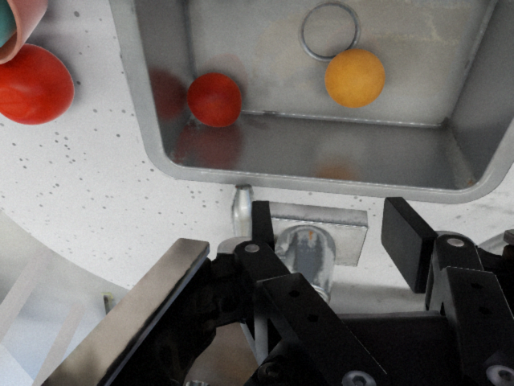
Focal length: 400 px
[INFO] closer_to_gripper the orange fruit near (358,77) vs the red fruit near (223,103): the orange fruit
[INFO] pixel (475,19) left/right of gripper: right
[INFO] Cam view up-or-down from the gripper's centerline for pixel (337,231): down
[INFO] pixel (374,185) left-right offset from the fingertips: right 59 millimeters
[INFO] pixel (337,231) forward separation from the gripper tips along the gripper's pointing direction: 119 millimeters
[INFO] left/right shift for pixel (337,231): right 36 millimeters
[INFO] pixel (475,19) above/below tool axis (wrist cam): up 76 millimeters
